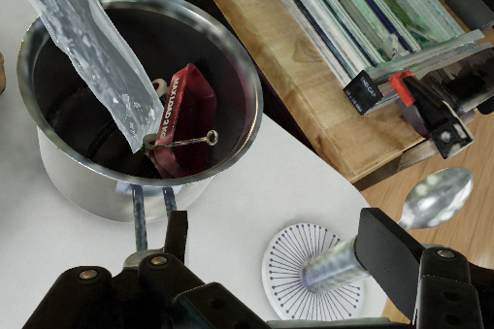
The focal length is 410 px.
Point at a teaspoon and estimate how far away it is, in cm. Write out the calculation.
Location: (431, 211)
Edges: (418, 182), (452, 216)
Span in pixels = √((452 - 418)² + (216 - 182)²) = 48 px
True span ≈ 3.2 cm
Depth = focal length × true span / span in pixels = 410 × 3.2 / 48 = 27.3 cm
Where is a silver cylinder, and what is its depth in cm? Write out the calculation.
Location: (326, 277)
Edges: (326, 250), (339, 288)
Span in pixels = √((339 - 326)² + (288 - 250)²) = 40 px
True span ≈ 3.2 cm
Depth = focal length × true span / span in pixels = 410 × 3.2 / 40 = 32.8 cm
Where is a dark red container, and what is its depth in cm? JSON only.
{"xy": [192, 98], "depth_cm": 37.0}
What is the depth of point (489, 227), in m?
1.560
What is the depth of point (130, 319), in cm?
10.9
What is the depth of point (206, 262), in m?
0.357
